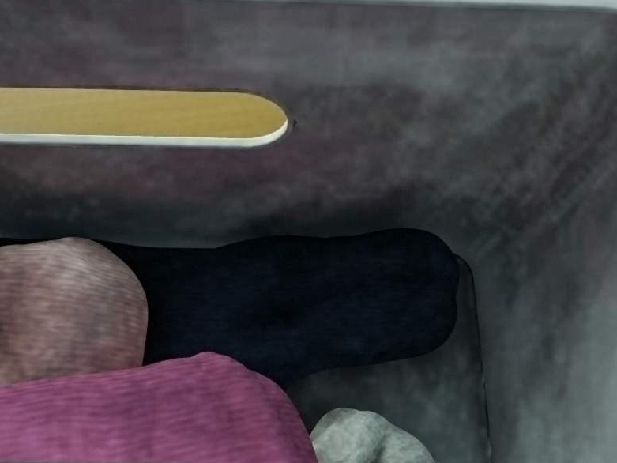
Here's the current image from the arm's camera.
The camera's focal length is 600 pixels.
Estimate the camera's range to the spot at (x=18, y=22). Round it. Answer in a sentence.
I'd say 13 centimetres.
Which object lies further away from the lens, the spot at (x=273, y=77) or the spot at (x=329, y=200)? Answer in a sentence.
It's the spot at (x=329, y=200).
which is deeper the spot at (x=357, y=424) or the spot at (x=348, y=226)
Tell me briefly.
Farther: the spot at (x=348, y=226)
